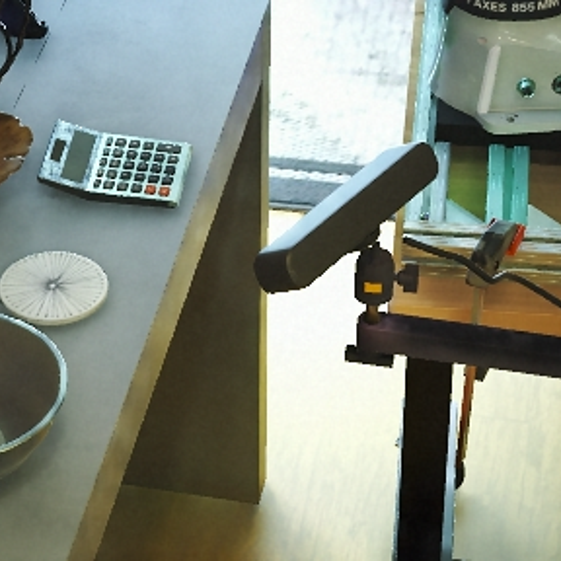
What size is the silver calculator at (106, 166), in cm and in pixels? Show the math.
Actual span ~ 14.2 cm
Opposite edges: (45, 155), (184, 180)
Span in pixels = sqrt((184 - 45)**2 + (180 - 155)**2) = 141 px
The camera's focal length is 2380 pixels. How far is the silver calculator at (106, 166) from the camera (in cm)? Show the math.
Depth = focal length * actual span / span in pixels = 2380 * 14.2 / 141 = 239.7 cm
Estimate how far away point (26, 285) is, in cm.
225.4
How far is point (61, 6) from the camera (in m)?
2.648
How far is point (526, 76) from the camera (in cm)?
228.8
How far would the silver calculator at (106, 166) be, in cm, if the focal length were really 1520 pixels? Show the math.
Depth = focal length * actual span / span in pixels = 1520 * 14.2 / 141 = 153.1 cm
